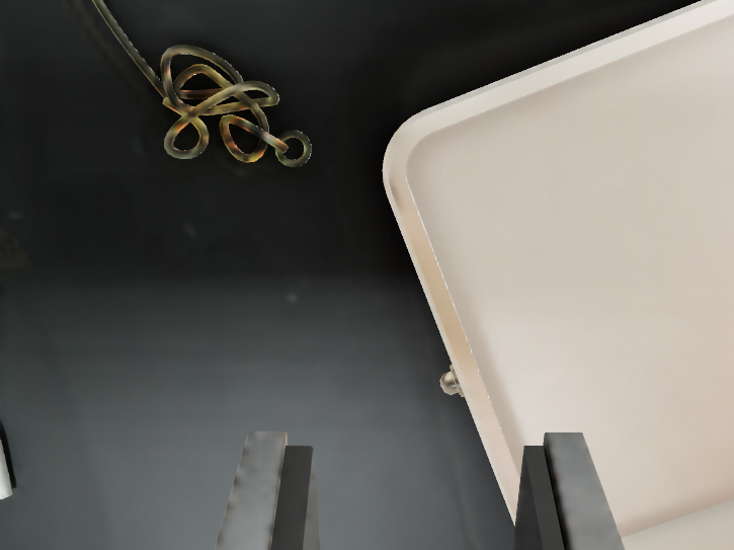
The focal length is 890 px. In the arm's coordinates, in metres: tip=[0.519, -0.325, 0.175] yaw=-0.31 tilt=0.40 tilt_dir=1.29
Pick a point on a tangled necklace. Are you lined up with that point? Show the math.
Tangled necklace: at (169, 90)
Going straight down, the gripper lands at: (407, 344)
Offset right in the picture ≈ -0.046 m
Offset up in the picture ≈ 0.051 m
Picture right, in the arm's axes = (cos(yaw), sin(yaw)) = (cos(-0.31), sin(-0.31)) = (0.952, -0.305)
Picture up, in the arm's axes = (-sin(yaw), cos(yaw)) = (0.305, 0.952)
Move = offset right · picture right + offset up · picture up = -0.046 · (0.952, -0.305) + 0.051 · (0.305, 0.952) = (-0.028, 0.063) m
Target = tip + move = (0.519, -0.325) + (-0.028, 0.063) = (0.491, -0.262) m
Distance to move = √((-0.028)² + 0.063²) = 0.069 m
Lined up (within 0.02 m)? 0.069 ≥ 0.02, so no
